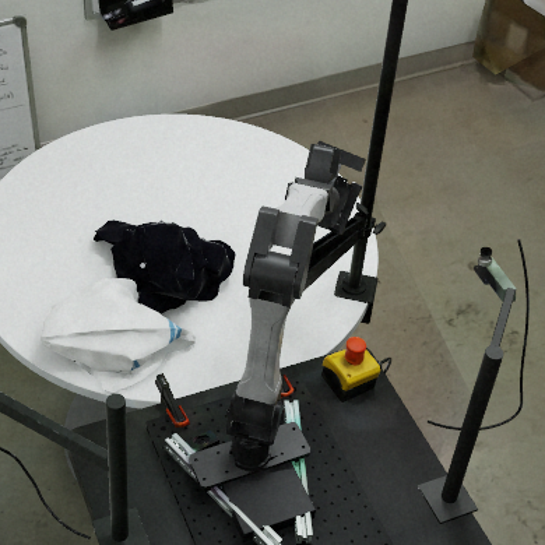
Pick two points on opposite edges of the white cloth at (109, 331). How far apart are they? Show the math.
True span ~ 23.1 cm
Opposite edges: (69, 296), (153, 370)
Apparent span = sqrt((153 - 69)**2 + (370 - 296)**2) = 112 px
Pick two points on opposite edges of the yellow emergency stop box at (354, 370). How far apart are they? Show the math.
True span ~ 10.4 cm
Opposite edges: (327, 383), (377, 360)
Apparent span = sqrt((377 - 327)**2 + (383 - 360)**2) = 55 px
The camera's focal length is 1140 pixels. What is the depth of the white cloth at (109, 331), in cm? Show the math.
Depth = focal length * true span / apparent span = 1140 * 23.1 / 112 = 235.1 cm
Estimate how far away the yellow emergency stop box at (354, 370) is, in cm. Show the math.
Depth = focal length * true span / apparent span = 1140 * 10.4 / 55 = 215.6 cm
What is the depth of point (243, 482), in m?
1.901
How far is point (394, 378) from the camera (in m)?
3.193
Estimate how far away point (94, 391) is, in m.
2.211
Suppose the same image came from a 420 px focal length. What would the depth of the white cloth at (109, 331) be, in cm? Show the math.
Depth = focal length * true span / apparent span = 420 * 23.1 / 112 = 86.6 cm
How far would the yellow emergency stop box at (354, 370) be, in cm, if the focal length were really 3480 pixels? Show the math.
Depth = focal length * true span / apparent span = 3480 * 10.4 / 55 = 658.0 cm
